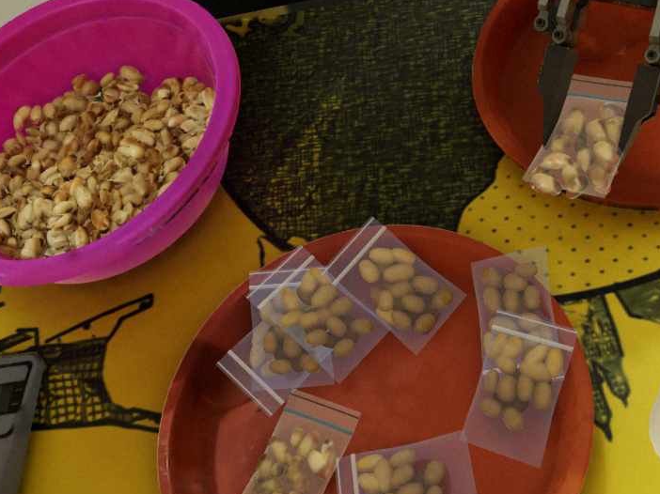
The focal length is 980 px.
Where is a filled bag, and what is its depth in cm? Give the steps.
Pixel: (498, 408)
Endpoints: (499, 454), (537, 319)
Apparent size = √((537 - 499)² + (454 - 319)²) = 140 px
Real size ≈ 7.8 cm
Distance = focal length × real size / apparent size = 980 × 7.8 / 140 = 54.6 cm
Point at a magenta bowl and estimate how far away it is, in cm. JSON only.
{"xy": [185, 42], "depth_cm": 71.9}
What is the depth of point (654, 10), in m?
0.54
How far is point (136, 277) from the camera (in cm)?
68.4
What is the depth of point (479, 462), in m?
0.55
